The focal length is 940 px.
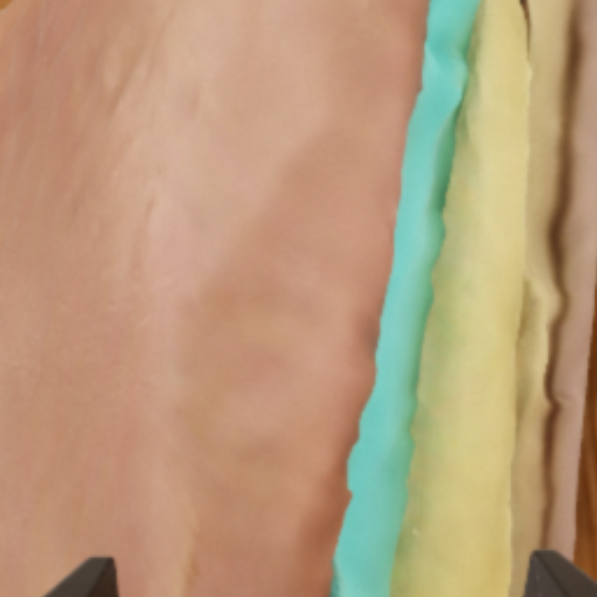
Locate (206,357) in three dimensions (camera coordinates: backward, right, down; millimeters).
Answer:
(-200, -19, 13)

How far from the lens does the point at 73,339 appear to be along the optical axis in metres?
0.23

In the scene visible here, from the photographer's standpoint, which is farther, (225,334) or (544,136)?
(544,136)

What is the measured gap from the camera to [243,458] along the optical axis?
193 millimetres

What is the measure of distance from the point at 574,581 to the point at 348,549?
124 millimetres

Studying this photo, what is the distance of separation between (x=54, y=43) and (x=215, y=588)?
0.17 meters

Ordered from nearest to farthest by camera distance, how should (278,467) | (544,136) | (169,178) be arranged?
(278,467) < (169,178) < (544,136)

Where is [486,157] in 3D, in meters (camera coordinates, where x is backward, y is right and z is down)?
(-0.246, 0.049, -0.037)

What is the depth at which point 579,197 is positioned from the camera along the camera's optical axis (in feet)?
0.89

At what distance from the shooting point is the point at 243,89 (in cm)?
21.3

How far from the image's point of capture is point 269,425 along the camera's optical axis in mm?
193

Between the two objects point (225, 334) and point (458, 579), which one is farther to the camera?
point (458, 579)

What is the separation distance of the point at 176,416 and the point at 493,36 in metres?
0.13

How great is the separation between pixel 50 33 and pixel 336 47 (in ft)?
0.39

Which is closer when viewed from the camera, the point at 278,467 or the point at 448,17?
the point at 278,467

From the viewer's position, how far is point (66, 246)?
24.5 cm

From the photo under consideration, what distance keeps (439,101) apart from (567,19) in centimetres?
6.7

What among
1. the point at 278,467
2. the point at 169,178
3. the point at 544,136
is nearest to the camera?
the point at 278,467

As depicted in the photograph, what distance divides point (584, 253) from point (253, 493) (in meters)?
0.13

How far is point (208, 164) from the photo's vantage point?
0.698 feet

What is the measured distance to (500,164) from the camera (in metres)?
0.25

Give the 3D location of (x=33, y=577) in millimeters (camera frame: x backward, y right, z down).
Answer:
(-225, -63, 67)

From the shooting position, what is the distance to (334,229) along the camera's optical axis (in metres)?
0.20
